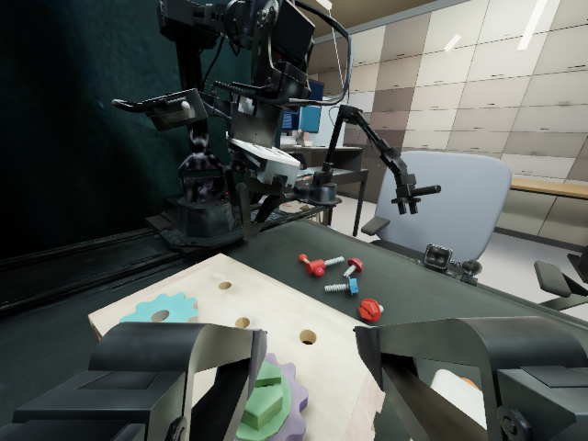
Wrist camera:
<question>Compute the depth difference, the spot at column 106, row 11 minus the red headed screw near column 371, row 308. Report lengths in meters.</question>
<answer>0.112 m</answer>
<question>Compute the depth difference, the spot at column 140, row 14 minus the spot at column 1, row 342. Report lengths in meters.</question>
<answer>0.198 m</answer>
<question>Compute the depth difference, the spot at column 86, row 220 minus the spot at column 367, row 373. Report lengths in meters.</question>
<answer>0.380 m</answer>
